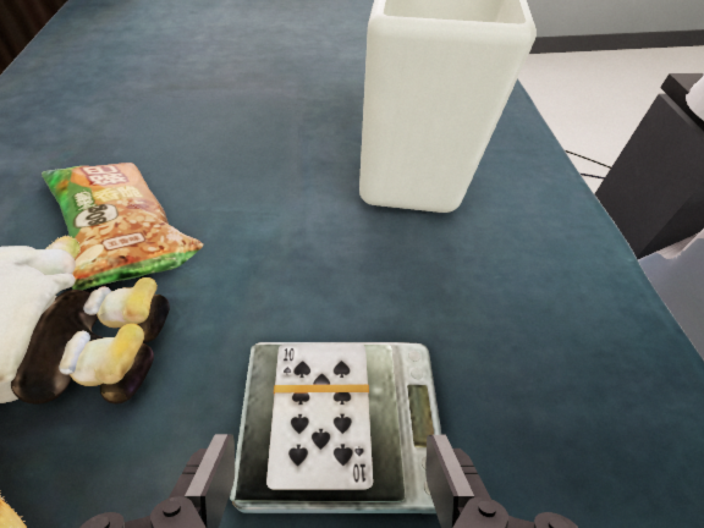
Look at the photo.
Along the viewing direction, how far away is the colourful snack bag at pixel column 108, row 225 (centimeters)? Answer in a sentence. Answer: The colourful snack bag at pixel column 108, row 225 has a depth from the camera of 35.0 cm.
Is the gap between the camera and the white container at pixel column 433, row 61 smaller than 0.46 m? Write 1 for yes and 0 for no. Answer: 1
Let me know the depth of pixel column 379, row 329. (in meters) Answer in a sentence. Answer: The z-distance from the camera to pixel column 379, row 329 is 0.323 m.
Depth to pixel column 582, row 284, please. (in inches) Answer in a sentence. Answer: The estimated depth of pixel column 582, row 284 from the camera is 14.1 in.
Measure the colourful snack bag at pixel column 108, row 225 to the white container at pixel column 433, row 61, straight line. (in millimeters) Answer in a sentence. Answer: The colourful snack bag at pixel column 108, row 225 and the white container at pixel column 433, row 61 are 293 mm apart.
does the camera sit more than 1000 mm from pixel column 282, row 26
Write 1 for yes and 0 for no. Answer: 0
